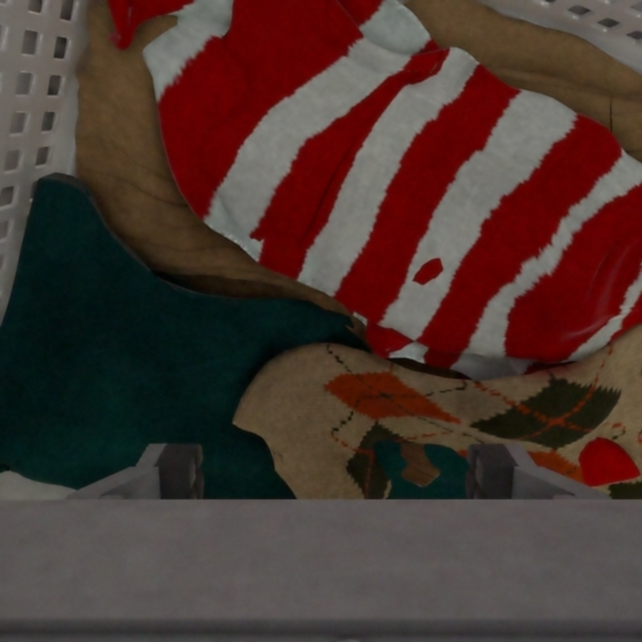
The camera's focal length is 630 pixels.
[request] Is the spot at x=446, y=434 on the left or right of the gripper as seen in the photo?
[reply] My answer: right.
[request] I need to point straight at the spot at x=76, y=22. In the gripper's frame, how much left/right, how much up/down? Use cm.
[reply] It's 6.7 centimetres left and 12.2 centimetres up in the gripper's frame.
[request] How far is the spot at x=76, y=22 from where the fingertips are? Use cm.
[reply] Close to 14.0 centimetres.
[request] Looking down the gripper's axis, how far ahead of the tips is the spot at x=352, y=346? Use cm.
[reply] About 2.2 centimetres.
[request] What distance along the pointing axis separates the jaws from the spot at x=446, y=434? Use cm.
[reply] 3.1 centimetres forward.
